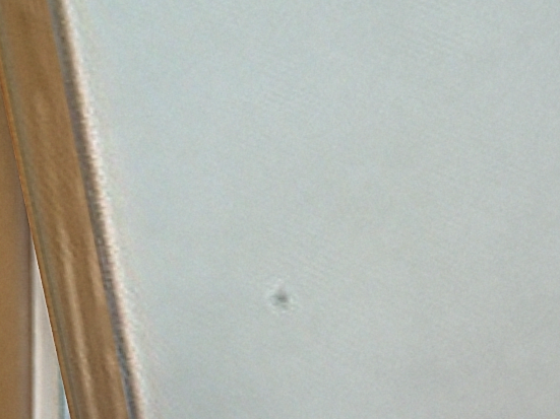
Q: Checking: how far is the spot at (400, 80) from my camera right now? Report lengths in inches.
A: 4 inches, roughly.
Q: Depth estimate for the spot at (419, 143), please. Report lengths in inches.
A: I'd say 4 inches.
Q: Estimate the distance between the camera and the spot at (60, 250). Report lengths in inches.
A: Roughly 5 inches.
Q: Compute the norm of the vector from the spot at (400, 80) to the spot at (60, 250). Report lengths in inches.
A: They're about 2 inches apart.
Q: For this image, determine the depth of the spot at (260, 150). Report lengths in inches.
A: I'd estimate 4 inches.
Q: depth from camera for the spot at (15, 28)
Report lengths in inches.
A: Its depth is about 4 inches.
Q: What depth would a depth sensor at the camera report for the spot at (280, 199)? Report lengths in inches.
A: 4 inches or so.
